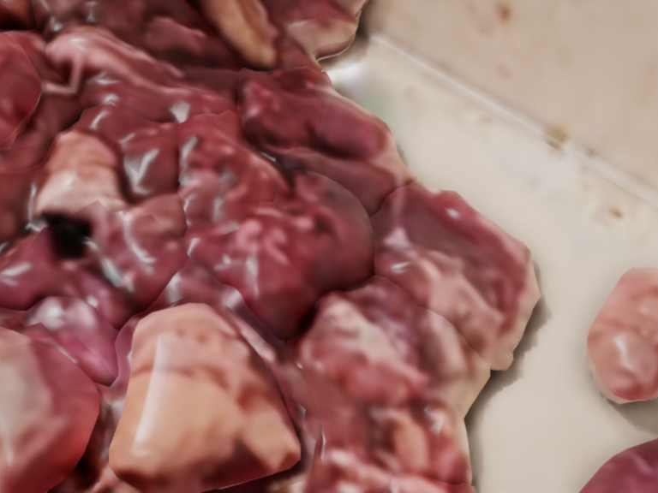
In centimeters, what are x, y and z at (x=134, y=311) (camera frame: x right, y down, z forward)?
(-3.7, 1.3, 17.1)

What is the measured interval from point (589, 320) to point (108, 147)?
0.122 m

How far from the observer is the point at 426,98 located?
0.819ft

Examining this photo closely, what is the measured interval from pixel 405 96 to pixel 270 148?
5.8 cm

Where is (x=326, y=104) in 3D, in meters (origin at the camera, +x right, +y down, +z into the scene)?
(-0.001, -0.036, 0.226)

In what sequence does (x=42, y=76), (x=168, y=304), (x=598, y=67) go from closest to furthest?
(x=168, y=304)
(x=42, y=76)
(x=598, y=67)

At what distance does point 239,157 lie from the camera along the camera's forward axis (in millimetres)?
188

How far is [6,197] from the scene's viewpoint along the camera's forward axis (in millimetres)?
173

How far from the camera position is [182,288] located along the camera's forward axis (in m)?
0.168

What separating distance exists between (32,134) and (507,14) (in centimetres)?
12.5

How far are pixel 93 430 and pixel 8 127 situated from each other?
6.5 centimetres

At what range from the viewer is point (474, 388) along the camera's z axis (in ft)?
0.651

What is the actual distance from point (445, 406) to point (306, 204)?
0.053 m

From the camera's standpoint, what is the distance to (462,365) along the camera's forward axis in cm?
19.4

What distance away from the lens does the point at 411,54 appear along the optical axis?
0.256 meters

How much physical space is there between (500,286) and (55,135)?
10.5 centimetres

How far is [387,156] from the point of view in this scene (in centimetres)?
22.5

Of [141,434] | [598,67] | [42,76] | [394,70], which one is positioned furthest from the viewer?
[394,70]

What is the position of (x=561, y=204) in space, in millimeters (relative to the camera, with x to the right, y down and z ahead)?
(62, -11, 236)

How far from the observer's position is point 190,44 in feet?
0.710

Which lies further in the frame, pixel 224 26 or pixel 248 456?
pixel 224 26

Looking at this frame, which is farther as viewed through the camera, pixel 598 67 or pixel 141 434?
pixel 598 67

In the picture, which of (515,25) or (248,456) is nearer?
(248,456)
